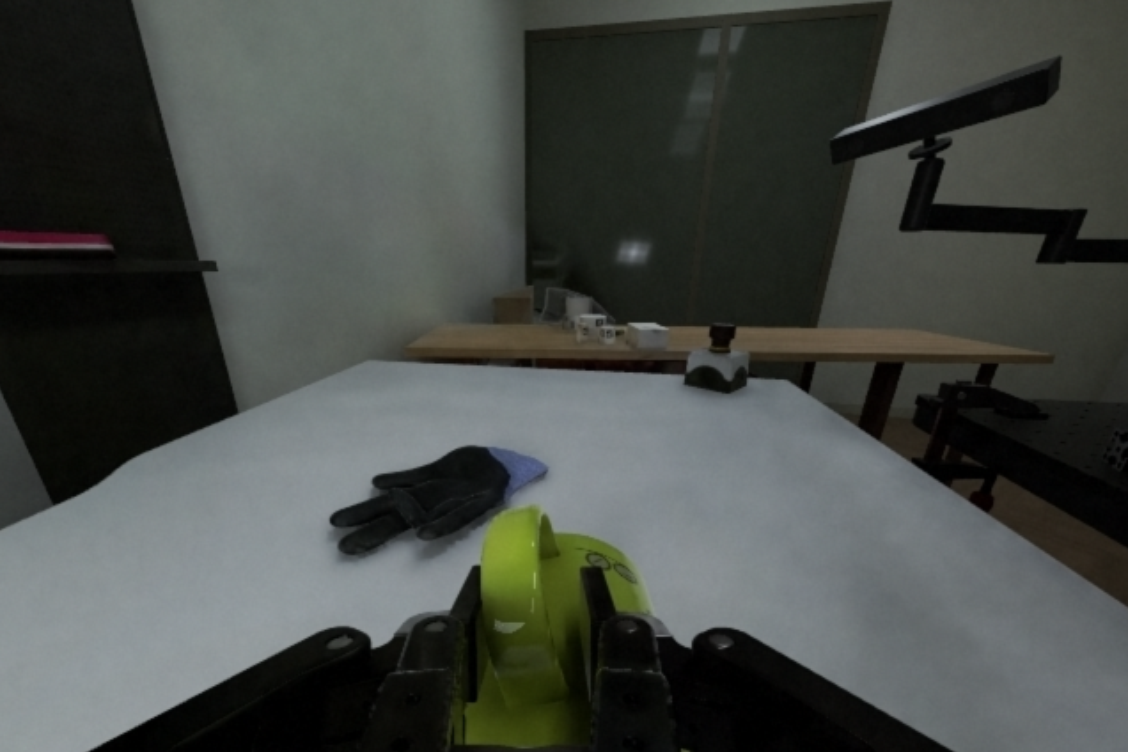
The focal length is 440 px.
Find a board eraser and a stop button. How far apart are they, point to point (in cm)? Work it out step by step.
Board eraser: pixel (77, 252), depth ≈ 58.3 cm
Stop button: pixel (706, 369), depth ≈ 71.3 cm
Difference in the image plane ≈ 89.2 cm
Depth difference = 71.3 - 58.3 = 13.0 cm
Straight-line distance = √(difference in the image plane² + depth difference²) = √(89.2² + 13.0²) = 90.1 cm
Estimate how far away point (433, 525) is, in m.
0.300
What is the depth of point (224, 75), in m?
0.827
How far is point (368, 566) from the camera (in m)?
0.295
